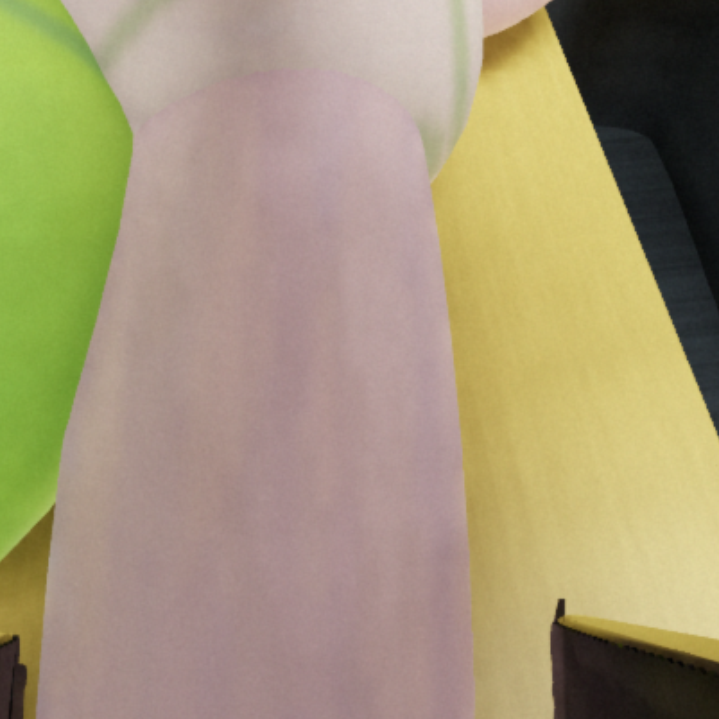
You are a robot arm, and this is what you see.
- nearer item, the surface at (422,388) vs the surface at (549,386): The surface at (422,388)
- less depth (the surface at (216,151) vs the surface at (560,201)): The surface at (216,151)
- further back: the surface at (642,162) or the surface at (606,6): The surface at (642,162)
